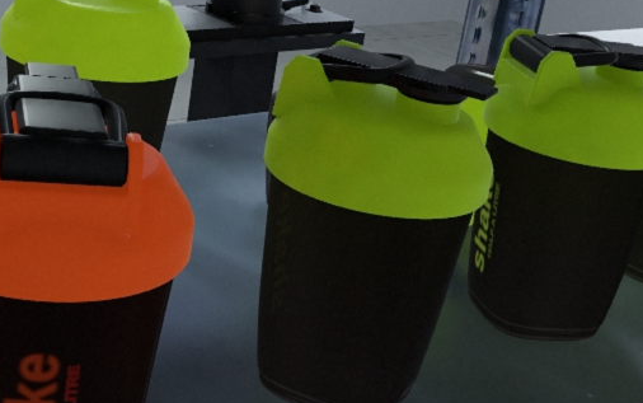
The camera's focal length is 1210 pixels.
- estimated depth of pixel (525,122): 53.3 cm
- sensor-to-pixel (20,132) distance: 32.1 cm
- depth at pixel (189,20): 101.6 cm
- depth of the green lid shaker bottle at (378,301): 44.5 cm
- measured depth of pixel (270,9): 104.9 cm
